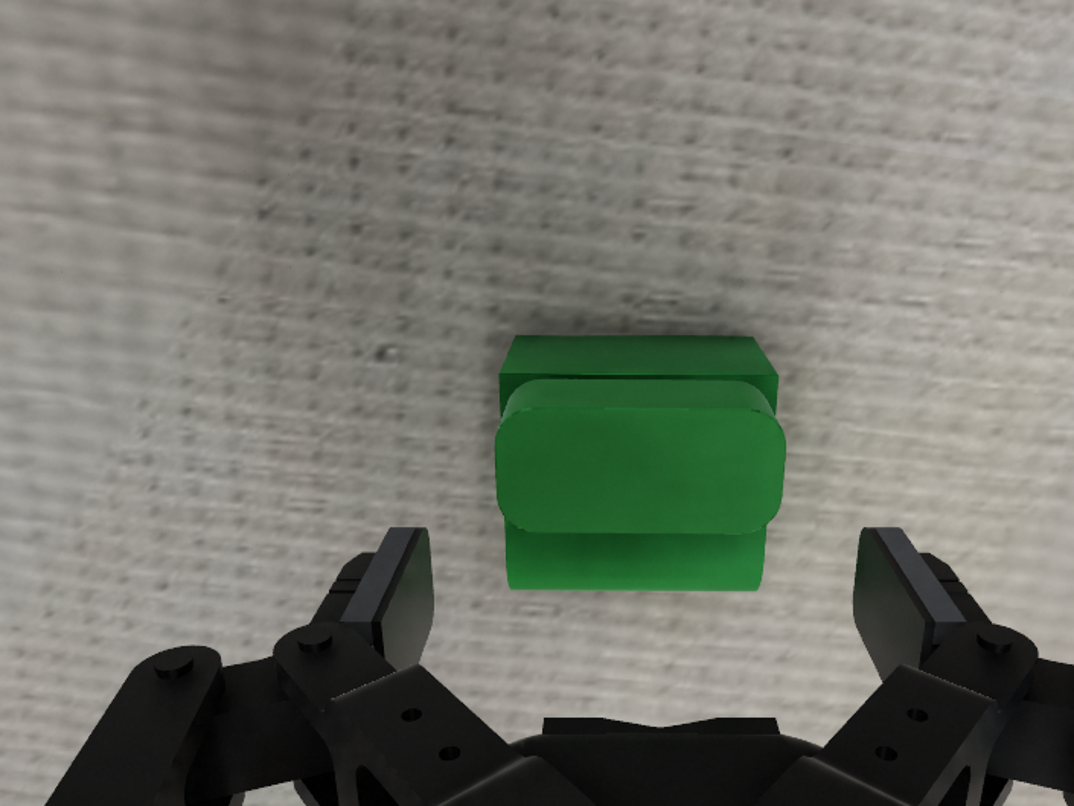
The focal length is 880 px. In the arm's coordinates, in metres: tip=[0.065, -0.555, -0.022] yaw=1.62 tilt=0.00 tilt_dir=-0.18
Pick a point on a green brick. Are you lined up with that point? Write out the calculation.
Green brick: at (683, 471)
Where the gripper would land: (638, 501)
Gap right in the picture ≈ 0.009 m
Gap up in the picture ≈ 0.016 m
Picture right, in the arm's axes = (cos(yaw), sin(yaw)) = (cos(1.62), sin(1.62)) = (-0.049, 0.999)
Picture up, in the arm's axes = (-sin(yaw), cos(yaw)) = (-0.999, -0.049)
Move = gap right × picture right + gap up × picture up = 0.009 × (-0.049, 0.999) + 0.016 × (-0.999, -0.049) = (-0.016, 0.008) m
New position = tip + move = (0.065, -0.555) + (-0.016, 0.008) = (0.049, -0.547) m
Length of the move = √((-0.016)² + 0.008²) = 0.018 m
Lined up (within 0.02 m)? 0.018 < 0.02, so yes
